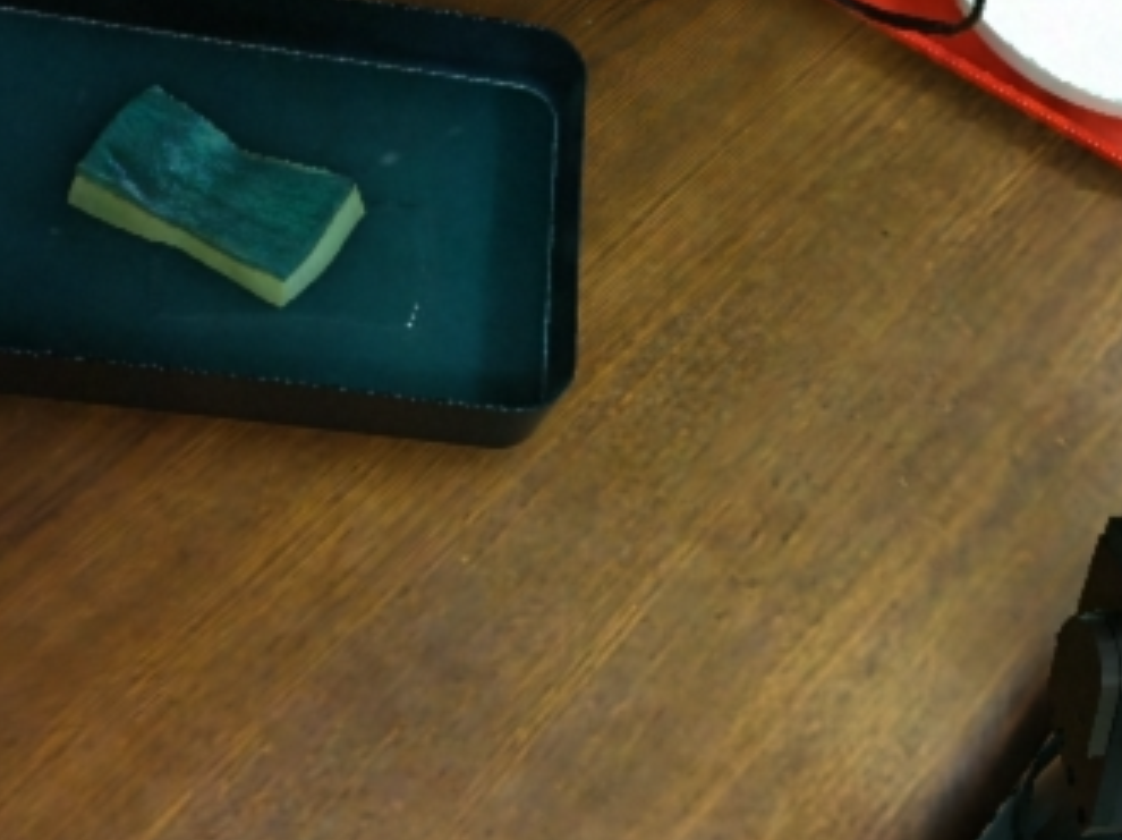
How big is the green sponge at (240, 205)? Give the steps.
Actual size ≈ 9.8 cm
Opposite edges: (98, 136), (336, 252)
Size in pixels = √((336 - 98)² + (252 - 136)²) = 265 px
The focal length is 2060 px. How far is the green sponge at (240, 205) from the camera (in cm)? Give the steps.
Depth = focal length × actual size / size in pixels = 2060 × 9.8 / 265 = 76.2 cm
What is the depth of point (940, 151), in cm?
91.4
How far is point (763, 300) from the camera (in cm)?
84.6
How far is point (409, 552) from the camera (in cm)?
74.6
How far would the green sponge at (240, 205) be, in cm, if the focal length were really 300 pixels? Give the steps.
Depth = focal length × actual size / size in pixels = 300 × 9.8 / 265 = 11.1 cm
